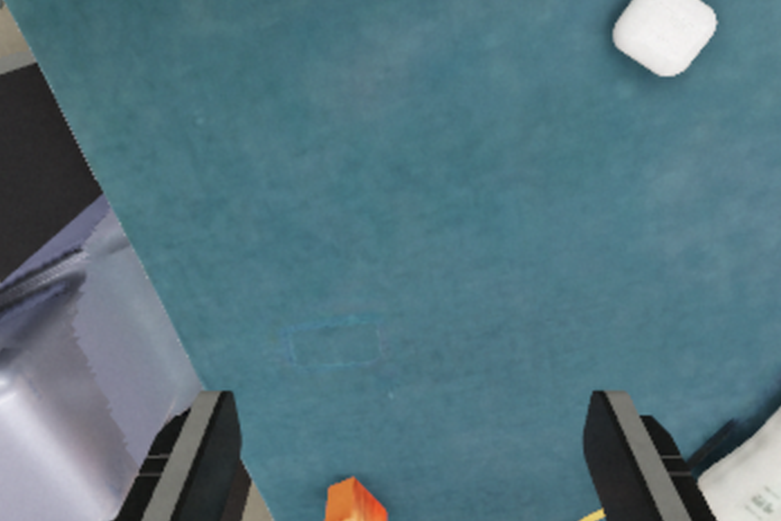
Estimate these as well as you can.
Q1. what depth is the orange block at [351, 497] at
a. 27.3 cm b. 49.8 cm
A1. b.

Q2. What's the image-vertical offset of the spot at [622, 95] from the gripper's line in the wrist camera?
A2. 1.1 cm up.

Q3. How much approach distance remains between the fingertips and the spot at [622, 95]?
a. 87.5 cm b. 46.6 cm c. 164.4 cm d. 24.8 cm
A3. d.

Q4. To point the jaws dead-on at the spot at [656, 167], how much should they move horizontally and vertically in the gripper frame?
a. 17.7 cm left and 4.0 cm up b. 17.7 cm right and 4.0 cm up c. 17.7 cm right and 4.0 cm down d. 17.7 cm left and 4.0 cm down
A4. c.

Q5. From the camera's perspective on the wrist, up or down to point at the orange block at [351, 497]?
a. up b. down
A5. b.

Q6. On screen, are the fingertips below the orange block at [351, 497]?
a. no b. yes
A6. a.

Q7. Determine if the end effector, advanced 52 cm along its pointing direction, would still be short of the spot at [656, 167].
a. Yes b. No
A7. b.

